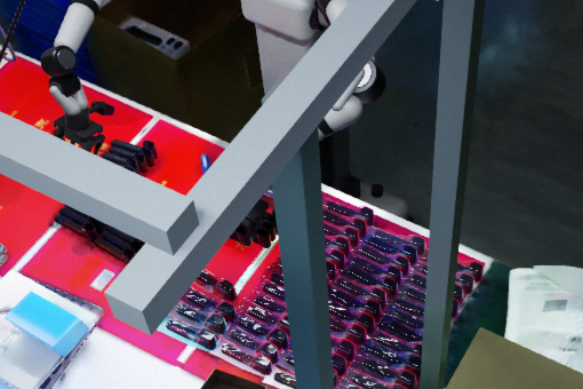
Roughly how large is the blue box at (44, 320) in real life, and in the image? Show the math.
Actual size ~ 15.9 cm
Endpoints: (16, 304), (78, 341)
Apparent size = sqrt((78 - 16)**2 + (341 - 304)**2) = 72 px
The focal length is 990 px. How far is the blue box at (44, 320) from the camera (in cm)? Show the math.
Depth = focal length * actual size / apparent size = 990 * 15.9 / 72 = 218.6 cm
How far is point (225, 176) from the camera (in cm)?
91.7
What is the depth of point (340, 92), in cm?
102.3
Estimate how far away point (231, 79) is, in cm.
340.7
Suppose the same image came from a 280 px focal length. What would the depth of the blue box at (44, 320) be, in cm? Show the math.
Depth = focal length * actual size / apparent size = 280 * 15.9 / 72 = 61.8 cm
